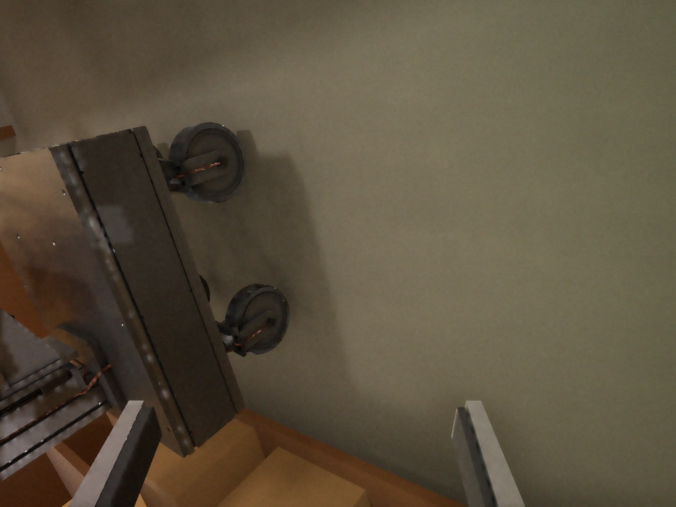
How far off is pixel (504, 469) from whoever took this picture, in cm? Seen from the camera, pixel (504, 469) lies at a depth of 10.6 centimeters.
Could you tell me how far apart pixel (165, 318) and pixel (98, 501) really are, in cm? The direct distance between pixel (165, 318) and pixel (98, 501) works out to 66.4 centimeters.
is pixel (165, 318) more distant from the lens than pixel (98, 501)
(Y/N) Y.
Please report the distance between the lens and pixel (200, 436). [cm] Pixel (200, 436) sits 79.1 centimeters from the camera.
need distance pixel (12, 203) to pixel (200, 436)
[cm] From pixel (12, 203) to pixel (200, 436) it is 52.4 centimeters.
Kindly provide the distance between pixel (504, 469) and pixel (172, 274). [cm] The direct distance between pixel (504, 469) and pixel (172, 274) works out to 69.2 centimeters.
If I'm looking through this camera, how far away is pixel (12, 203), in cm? Seen from the camera, pixel (12, 203) lies at a depth of 79.4 centimeters.
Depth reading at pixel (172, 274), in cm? Looking through the camera, pixel (172, 274) is about 72.8 centimeters away.
